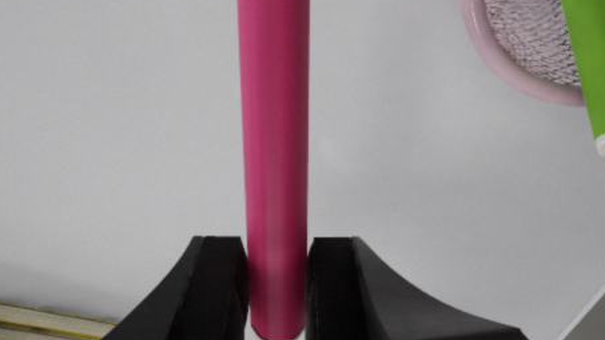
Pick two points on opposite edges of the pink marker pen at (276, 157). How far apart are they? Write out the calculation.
Actual span ≈ 1.4 cm
Edge pixels: (243, 159), (308, 157)
Span in the image = √((308 − 243)² + (159 − 157)²) = 65 px
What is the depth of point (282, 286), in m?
0.124
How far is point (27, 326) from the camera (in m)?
0.342
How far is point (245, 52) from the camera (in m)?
0.104
